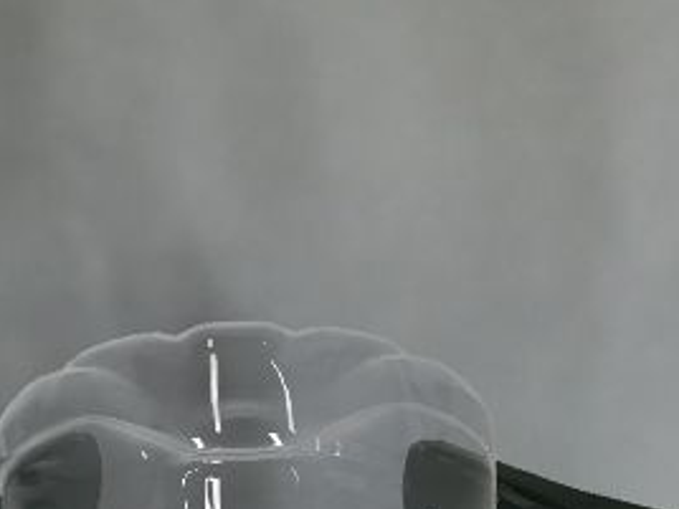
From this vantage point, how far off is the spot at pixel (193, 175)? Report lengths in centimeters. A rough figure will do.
15 cm
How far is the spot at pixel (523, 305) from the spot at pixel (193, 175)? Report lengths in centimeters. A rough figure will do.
10 cm
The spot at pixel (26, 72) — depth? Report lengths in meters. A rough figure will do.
0.13 m
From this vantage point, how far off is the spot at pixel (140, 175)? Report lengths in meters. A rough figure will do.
0.14 m
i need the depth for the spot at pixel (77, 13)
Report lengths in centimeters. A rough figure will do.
13 cm
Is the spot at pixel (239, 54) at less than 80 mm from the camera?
no
